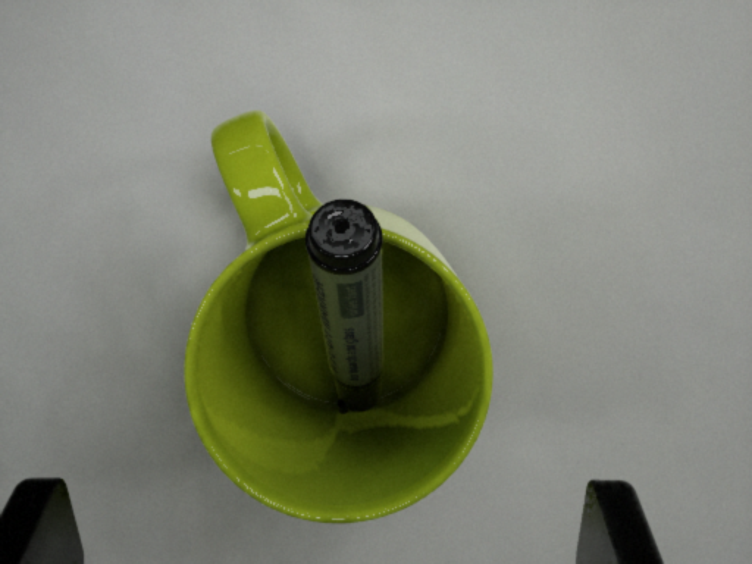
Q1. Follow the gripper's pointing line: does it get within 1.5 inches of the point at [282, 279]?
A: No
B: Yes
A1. A

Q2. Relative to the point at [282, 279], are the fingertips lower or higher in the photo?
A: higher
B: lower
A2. B

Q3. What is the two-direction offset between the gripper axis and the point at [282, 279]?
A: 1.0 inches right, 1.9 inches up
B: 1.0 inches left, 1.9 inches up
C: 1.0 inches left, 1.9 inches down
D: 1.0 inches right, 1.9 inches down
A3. C

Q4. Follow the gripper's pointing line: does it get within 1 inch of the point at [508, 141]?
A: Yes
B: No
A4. B

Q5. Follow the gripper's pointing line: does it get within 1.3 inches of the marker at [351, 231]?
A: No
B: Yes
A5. B

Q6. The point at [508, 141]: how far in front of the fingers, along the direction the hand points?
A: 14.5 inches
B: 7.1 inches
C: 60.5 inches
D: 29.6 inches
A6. B

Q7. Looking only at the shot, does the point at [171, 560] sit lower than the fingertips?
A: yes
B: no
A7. A

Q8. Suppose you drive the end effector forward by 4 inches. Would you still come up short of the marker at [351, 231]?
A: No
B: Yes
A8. A

